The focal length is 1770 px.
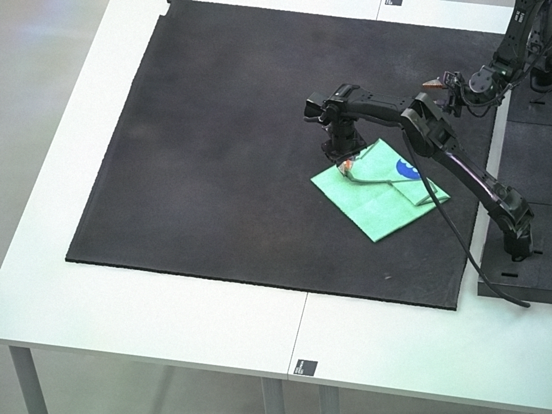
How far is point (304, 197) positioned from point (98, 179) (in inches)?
21.38

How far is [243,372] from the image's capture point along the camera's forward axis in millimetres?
4197

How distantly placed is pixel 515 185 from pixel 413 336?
507 millimetres

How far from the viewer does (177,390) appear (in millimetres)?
5056

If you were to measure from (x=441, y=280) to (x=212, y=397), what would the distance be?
1.00 metres

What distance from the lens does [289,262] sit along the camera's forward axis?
4.38 meters

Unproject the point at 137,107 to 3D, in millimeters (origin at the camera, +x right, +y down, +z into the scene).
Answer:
(-375, -269, 4772)

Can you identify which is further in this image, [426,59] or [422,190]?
[426,59]

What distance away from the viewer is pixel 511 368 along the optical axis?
413.3 cm

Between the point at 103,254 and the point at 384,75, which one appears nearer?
the point at 103,254

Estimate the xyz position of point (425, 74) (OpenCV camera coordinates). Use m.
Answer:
(0.405, -0.360, 4.784)

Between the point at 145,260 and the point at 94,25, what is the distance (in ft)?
6.17

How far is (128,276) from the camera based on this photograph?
4.40 meters

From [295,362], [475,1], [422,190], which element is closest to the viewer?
[295,362]

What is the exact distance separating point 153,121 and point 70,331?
2.329ft

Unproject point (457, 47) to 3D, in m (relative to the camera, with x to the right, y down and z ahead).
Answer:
(0.499, -0.437, 4.844)

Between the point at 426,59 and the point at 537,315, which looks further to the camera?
the point at 426,59

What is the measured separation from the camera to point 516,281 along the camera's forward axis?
4236mm

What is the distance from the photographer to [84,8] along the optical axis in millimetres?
6168

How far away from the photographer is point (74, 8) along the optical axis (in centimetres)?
617.0

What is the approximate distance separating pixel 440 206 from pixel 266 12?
1.09 metres

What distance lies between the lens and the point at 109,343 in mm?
4262

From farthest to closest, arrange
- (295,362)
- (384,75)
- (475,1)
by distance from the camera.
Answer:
(475,1), (384,75), (295,362)
